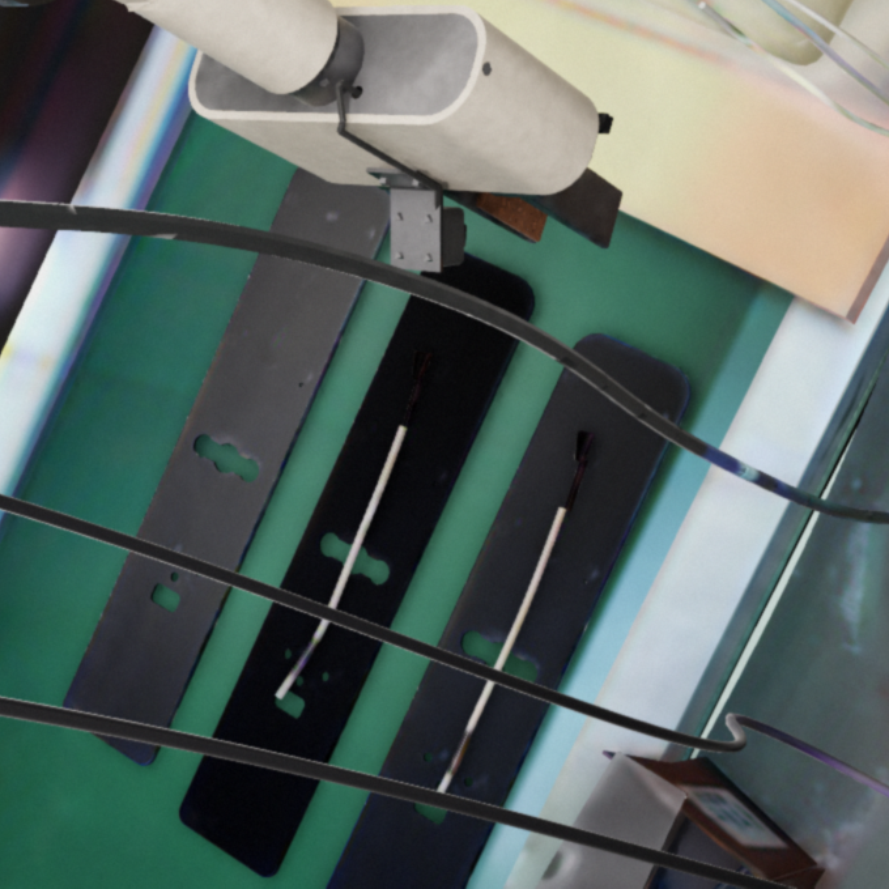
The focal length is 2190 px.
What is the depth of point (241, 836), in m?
1.26
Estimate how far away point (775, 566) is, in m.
1.15
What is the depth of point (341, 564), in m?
1.26
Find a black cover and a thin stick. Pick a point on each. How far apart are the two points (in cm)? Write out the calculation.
Black cover: pixel (613, 464), depth: about 118.2 cm
Thin stick: pixel (419, 370), depth: about 124.2 cm
Gap across the image: about 11.3 cm
Depth gap = 124.2 - 118.2 = 6.0 cm
Distance = sqrt(gap across the image^2 + depth gap^2) = sqrt(11.3^2 + 6.0^2) = 12.8 cm
